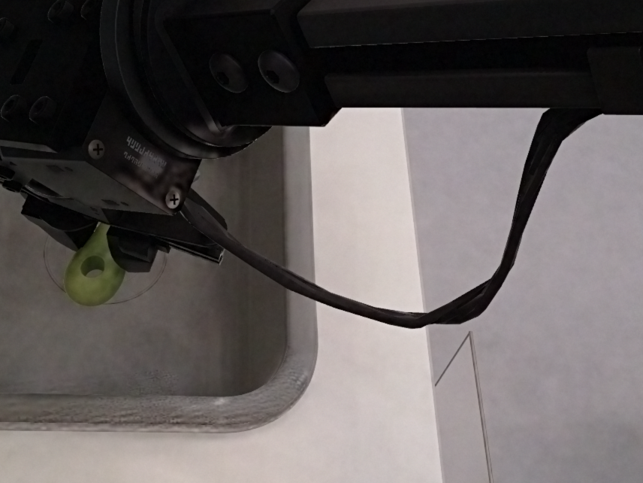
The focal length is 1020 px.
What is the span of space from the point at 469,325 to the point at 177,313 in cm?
79.5

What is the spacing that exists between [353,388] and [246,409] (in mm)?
47

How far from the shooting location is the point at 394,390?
41.9 centimetres

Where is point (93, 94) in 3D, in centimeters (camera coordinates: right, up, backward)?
(-4.6, 2.9, -20.6)

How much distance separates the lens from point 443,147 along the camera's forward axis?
1.404m

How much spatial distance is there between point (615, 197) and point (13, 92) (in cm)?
127.6

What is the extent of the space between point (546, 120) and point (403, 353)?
0.268 meters

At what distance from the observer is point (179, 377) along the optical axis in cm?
48.0

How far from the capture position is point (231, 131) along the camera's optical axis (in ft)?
0.699

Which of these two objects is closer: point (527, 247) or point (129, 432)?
point (129, 432)

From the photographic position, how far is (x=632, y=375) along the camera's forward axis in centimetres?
124.8

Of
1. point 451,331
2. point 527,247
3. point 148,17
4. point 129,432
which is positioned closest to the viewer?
point 148,17

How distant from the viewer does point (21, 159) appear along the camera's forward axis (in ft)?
0.715

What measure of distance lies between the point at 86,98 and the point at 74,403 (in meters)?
0.207

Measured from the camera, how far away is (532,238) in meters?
1.340

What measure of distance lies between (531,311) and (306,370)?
2.973 feet

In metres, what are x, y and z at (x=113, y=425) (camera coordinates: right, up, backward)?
(-0.079, -0.070, -0.388)

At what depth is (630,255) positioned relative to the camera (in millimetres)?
1352

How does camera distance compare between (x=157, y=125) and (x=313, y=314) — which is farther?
(x=313, y=314)

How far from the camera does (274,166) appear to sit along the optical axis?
0.484m

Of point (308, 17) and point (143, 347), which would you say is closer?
point (308, 17)

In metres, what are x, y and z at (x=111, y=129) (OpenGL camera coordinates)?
(-0.042, 0.022, -0.206)

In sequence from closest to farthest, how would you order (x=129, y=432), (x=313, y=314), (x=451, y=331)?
(x=129, y=432) < (x=313, y=314) < (x=451, y=331)
